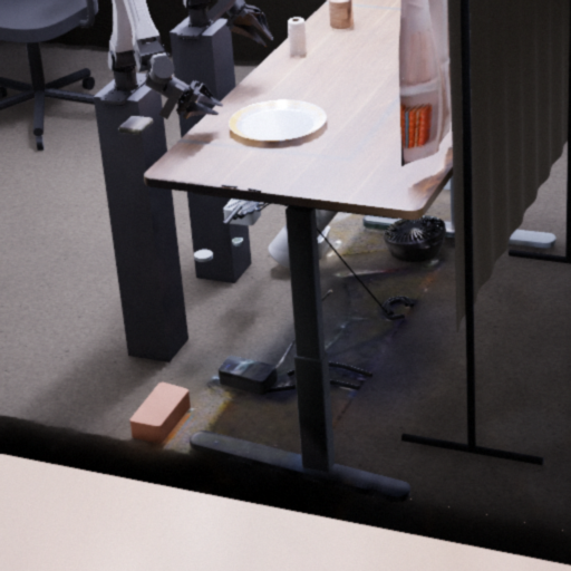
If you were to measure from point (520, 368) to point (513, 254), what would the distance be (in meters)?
0.673

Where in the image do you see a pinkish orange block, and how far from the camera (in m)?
(161, 406), 4.812 m

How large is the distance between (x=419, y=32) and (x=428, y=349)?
53.40 inches

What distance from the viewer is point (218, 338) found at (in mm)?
5231

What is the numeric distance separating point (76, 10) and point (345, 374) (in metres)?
2.212

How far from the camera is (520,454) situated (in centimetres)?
455.9

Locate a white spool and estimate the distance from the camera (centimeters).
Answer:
(299, 39), 487.5 centimeters

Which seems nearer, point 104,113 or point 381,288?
point 104,113

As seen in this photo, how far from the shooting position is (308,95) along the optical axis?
15.243 feet

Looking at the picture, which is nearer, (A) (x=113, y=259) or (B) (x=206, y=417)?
(B) (x=206, y=417)

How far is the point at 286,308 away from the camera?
17.594 feet

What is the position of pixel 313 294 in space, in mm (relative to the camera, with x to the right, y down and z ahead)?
(72, 24, 4263)

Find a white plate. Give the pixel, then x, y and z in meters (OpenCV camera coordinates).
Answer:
[286,124], at (0.001, -0.429, 4.483)

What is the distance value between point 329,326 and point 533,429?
2.733 ft

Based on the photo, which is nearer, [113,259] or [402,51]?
[402,51]

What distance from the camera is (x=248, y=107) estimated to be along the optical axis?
4.562 meters

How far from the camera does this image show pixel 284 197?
412.7 cm

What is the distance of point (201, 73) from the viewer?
16.965 ft

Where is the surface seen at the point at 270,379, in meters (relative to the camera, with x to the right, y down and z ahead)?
(-0.044, 0.277, 4.949)

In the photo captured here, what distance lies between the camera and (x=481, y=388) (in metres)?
4.889
